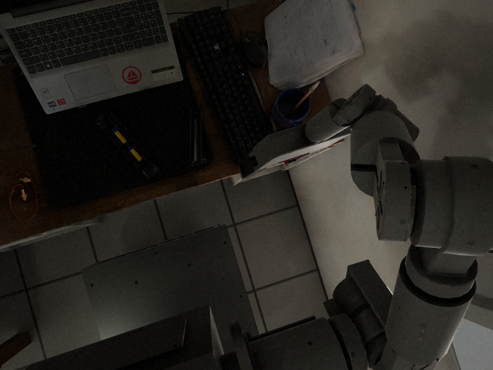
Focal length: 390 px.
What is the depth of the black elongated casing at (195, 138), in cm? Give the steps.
Actual size: about 14.1 cm
Opposite edges: (195, 108), (195, 161)
Size in pixels = 161 - 108 = 53 px
Depth = focal length * actual size / size in pixels = 390 * 14.1 / 53 = 103.8 cm
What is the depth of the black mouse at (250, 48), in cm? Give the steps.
Actual size: about 9.9 cm
Opposite edges: (242, 36), (263, 66)
Size in pixels = sqrt((263 - 242)^2 + (66 - 36)^2) = 37 px
Depth = focal length * actual size / size in pixels = 390 * 9.9 / 37 = 104.4 cm
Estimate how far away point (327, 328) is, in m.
0.549
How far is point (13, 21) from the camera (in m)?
0.847
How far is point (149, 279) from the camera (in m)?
1.338
